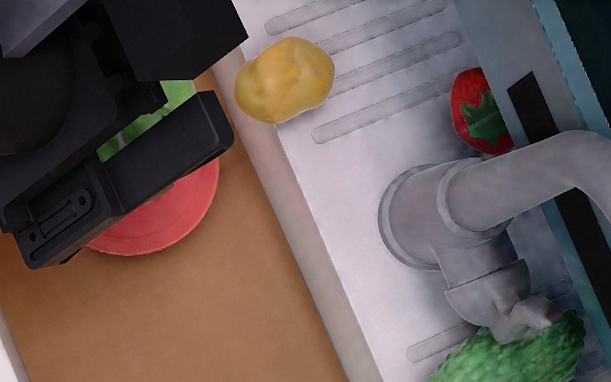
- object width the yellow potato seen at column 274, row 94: 3.2 centimetres
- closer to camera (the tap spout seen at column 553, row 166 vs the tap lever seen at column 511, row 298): The tap spout
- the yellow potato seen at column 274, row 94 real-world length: 4.5 centimetres
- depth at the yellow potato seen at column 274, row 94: 54.5 centimetres
